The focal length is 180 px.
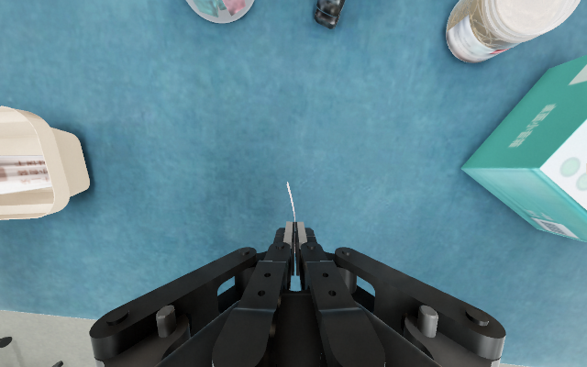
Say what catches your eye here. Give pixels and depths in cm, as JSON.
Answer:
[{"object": "clear jar", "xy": [464, 19], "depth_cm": 20.1}]

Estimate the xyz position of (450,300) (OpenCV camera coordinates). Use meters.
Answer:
(0.055, 0.041, 0.062)

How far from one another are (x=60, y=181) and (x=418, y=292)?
0.364 metres

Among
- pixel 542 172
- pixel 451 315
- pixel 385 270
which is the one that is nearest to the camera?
pixel 451 315

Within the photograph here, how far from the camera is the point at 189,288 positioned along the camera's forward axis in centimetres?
6.7

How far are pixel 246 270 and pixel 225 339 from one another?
0.047 m

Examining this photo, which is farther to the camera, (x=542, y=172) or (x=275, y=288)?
(x=542, y=172)

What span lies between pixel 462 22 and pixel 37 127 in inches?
19.65

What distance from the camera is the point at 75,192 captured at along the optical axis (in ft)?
0.796

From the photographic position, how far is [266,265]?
0.073 m

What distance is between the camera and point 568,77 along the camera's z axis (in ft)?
0.676

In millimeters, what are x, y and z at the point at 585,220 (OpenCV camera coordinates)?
(329, 42, 197)

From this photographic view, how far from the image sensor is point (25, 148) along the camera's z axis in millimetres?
256

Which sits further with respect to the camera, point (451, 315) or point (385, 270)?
point (385, 270)

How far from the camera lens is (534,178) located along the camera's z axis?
19.1 cm

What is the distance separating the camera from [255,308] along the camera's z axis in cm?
5.2

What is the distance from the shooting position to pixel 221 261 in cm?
8.4
